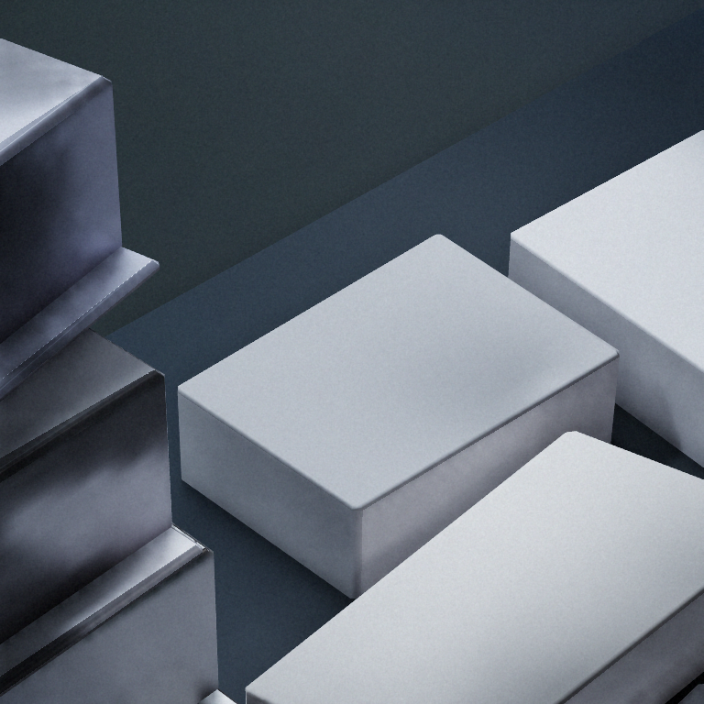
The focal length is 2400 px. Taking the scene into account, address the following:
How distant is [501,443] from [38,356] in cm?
17.1

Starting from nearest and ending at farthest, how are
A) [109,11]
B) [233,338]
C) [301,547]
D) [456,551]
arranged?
[456,551], [301,547], [233,338], [109,11]

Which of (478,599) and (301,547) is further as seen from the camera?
(301,547)

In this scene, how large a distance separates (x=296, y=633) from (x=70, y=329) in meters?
0.147

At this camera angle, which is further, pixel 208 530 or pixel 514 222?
pixel 514 222

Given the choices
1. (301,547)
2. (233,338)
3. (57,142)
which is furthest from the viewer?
(233,338)

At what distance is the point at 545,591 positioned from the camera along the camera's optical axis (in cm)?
45.1

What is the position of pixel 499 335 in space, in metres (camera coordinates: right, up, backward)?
(0.031, 0.004, -0.512)

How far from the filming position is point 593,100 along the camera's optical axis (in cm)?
63.3

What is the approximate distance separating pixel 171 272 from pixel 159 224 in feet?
0.069

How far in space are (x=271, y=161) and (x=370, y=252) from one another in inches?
2.45

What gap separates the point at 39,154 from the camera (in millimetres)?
334

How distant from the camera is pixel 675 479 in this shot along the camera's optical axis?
0.476m

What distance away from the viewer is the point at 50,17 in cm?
68.5

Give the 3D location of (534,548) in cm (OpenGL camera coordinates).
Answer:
(3.5, -3.8, -46.0)

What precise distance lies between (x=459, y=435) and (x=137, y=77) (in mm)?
213

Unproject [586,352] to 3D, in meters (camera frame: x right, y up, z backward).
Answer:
(0.050, 0.000, -0.508)

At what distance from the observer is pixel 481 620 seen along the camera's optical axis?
1.460 feet

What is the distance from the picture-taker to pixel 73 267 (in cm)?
35.2

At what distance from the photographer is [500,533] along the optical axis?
18.25 inches

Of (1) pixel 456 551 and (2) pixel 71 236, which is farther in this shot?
(1) pixel 456 551

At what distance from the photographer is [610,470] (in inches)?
18.83

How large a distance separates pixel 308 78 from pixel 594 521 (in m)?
0.230
